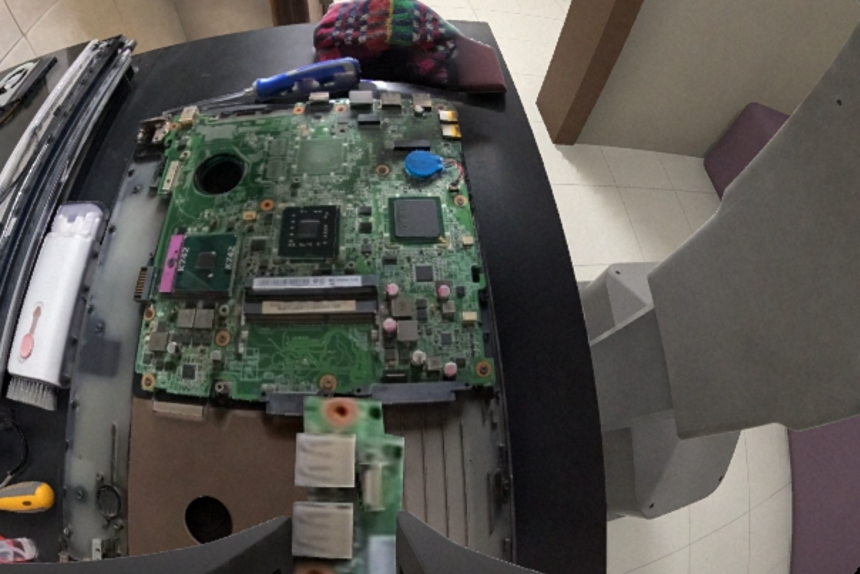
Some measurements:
Say the depth of the blue handled screwdriver @ (x=303, y=77). Answer in meters.
0.272 m.
From what the wrist cam shows, up or down to be dead-on the blue handled screwdriver @ (x=303, y=77)?
Up.
In the picture from the camera on the wrist, what's the up/down difference between the green laptop motherboard @ (x=393, y=255) and the gripper's direction line? Answer in meters.
0.079 m up.
Is the blue handled screwdriver @ (x=303, y=77) located on the left relative to the gripper in this image? Return a boolean.
True
Moving forward 0.07 m along where it's aimed, does the hand stay short of the green laptop motherboard @ (x=393, y=255)? Return a boolean.
True
Determine if the end effector, advanced 0.04 m along its pointing direction, would still be short of the white cleaning brush @ (x=51, y=369). Return a boolean.
True
The gripper should point straight at the white cleaning brush @ (x=51, y=369). How far must it move in each in-plane direction? Answer in meters.
0.182 m to the left, then 0.010 m up.
